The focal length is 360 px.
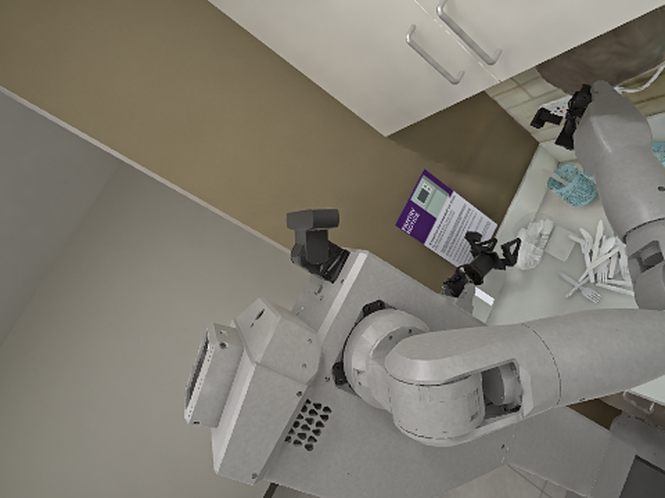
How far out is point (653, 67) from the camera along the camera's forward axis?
0.74 m

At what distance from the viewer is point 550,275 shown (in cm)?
112.8

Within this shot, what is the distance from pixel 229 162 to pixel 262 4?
0.36 meters

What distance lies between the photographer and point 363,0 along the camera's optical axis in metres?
0.66

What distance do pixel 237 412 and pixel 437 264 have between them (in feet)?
2.81

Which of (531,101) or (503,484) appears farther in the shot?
(503,484)

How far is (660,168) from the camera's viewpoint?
24.25 inches

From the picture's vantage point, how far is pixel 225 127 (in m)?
0.93

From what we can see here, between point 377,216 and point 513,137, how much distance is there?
595 millimetres

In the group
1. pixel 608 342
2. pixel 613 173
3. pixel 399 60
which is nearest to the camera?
pixel 608 342

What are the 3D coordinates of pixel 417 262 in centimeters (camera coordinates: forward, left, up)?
(115.7, -27.0, -4.2)

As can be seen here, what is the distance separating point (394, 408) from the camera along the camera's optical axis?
475 millimetres

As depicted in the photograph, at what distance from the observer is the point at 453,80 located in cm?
69.2

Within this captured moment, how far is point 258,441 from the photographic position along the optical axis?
495 millimetres

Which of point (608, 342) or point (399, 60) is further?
point (399, 60)

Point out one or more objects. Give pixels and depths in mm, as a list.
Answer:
- blue cup (588, 187): 1120 mm

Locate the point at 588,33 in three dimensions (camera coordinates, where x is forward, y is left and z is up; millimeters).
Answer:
(521, -364, 307)

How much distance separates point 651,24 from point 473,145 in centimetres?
54.7
